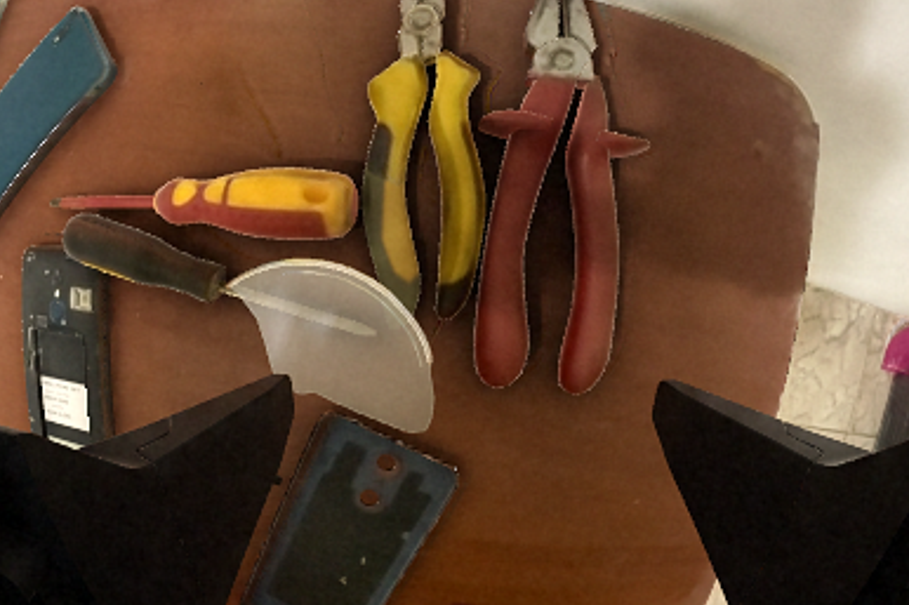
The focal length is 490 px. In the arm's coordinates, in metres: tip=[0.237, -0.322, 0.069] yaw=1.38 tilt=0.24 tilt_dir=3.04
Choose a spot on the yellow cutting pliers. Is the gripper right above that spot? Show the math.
Yellow cutting pliers: pixel (465, 189)
Going straight down, the gripper lands at: (466, 339)
Error right in the image: about -0.003 m
Error up in the image: about 0.064 m
Image right, in the arm's axes = (cos(yaw), sin(yaw)) = (cos(1.38), sin(1.38)) = (0.190, 0.982)
Image up, in the arm's axes = (-sin(yaw), cos(yaw)) = (-0.982, 0.190)
Move = error right * image right + error up * image up = -0.003 * (0.190, 0.982) + 0.064 * (-0.982, 0.190) = (-0.063, 0.009) m
Goal = tip + move = (0.237, -0.322) + (-0.063, 0.009) = (0.174, -0.313) m
Length of the move = sqrt((-0.063)^2 + 0.009^2) = 0.064 m
Lined up (within 0.02 m)? 0.064 >= 0.02, so no
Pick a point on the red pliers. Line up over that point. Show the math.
Red pliers: pixel (516, 187)
Going straight down, the gripper lands at: (466, 339)
Error right in the image: about 0.017 m
Error up in the image: about 0.063 m
Image right, in the arm's axes = (cos(yaw), sin(yaw)) = (cos(1.38), sin(1.38)) = (0.190, 0.982)
Image up, in the arm's axes = (-sin(yaw), cos(yaw)) = (-0.982, 0.190)
Move = error right * image right + error up * image up = 0.017 * (0.190, 0.982) + 0.063 * (-0.982, 0.190) = (-0.059, 0.029) m
Goal = tip + move = (0.237, -0.322) + (-0.059, 0.029) = (0.178, -0.293) m
Length of the move = sqrt((-0.059)^2 + 0.029^2) = 0.066 m
Lined up before the move (within 0.02 m)? 0.066 >= 0.02, so no
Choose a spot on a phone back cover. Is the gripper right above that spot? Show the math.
Phone back cover: pixel (399, 526)
Going straight down, the gripper lands at: (466, 339)
Error right in the image: about -0.029 m
Error up in the image: about -0.092 m
Image right, in the arm's axes = (cos(yaw), sin(yaw)) = (cos(1.38), sin(1.38)) = (0.190, 0.982)
Image up, in the arm's axes = (-sin(yaw), cos(yaw)) = (-0.982, 0.190)
Move = error right * image right + error up * image up = -0.029 * (0.190, 0.982) + (-0.092) * (-0.982, 0.190) = (0.085, -0.046) m
Goal = tip + move = (0.237, -0.322) + (0.085, -0.046) = (0.322, -0.368) m
Length of the move = sqrt(0.085^2 + (-0.046)^2) = 0.097 m
Lined up (within 0.02 m)? 0.097 >= 0.02, so no
